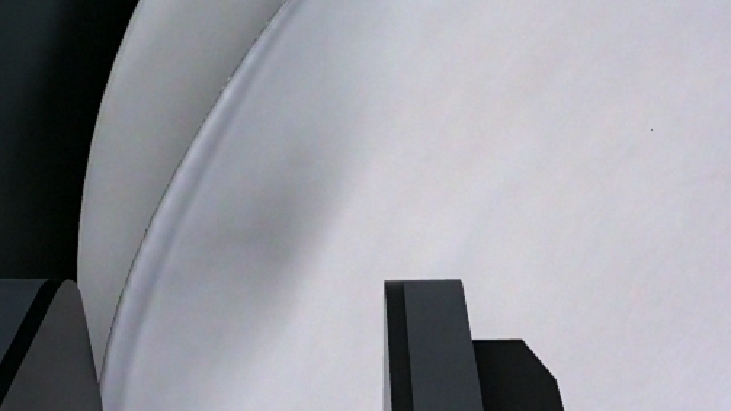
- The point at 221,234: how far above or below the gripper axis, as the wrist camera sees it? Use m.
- up by 0.005 metres
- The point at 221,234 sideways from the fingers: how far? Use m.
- left by 0.003 metres
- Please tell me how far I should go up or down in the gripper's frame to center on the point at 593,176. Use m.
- down by 0.010 metres
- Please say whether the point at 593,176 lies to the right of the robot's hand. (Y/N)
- Y
